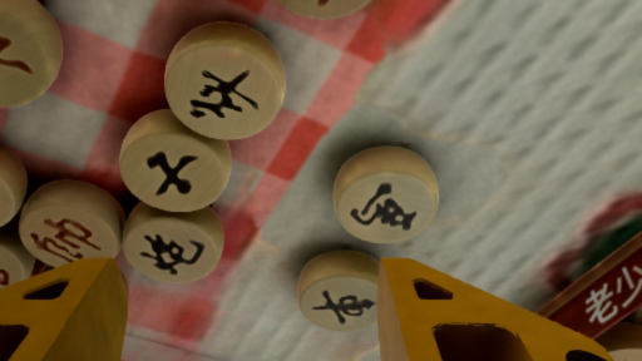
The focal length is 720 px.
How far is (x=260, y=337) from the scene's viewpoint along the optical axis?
0.758 ft

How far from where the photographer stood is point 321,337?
0.23 m

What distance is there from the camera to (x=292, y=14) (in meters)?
0.15

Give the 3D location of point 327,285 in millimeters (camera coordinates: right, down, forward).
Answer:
(2, 29, 198)

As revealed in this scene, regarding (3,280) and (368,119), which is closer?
(368,119)

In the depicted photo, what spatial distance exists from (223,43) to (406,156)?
5.3 cm

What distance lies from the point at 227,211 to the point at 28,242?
0.170ft

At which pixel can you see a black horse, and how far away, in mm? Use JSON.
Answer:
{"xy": [391, 212], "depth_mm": 179}

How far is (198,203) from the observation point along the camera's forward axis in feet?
0.58

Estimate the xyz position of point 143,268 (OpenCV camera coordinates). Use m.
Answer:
(-0.048, 0.024, 0.194)

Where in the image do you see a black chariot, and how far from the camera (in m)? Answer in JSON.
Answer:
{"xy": [334, 295], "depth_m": 0.201}

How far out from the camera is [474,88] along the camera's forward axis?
16.7 cm

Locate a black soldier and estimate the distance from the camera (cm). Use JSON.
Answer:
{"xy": [216, 69], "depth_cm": 15.2}

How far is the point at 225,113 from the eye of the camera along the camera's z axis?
160mm

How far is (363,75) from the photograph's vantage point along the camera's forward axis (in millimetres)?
165

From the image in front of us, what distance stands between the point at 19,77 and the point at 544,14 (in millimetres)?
113

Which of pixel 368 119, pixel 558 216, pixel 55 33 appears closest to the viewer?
pixel 55 33

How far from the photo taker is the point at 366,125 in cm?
17.5

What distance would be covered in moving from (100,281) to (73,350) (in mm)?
13

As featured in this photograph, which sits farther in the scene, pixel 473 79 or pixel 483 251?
pixel 483 251

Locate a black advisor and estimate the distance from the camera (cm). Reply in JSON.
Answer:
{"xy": [149, 157], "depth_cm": 16.8}
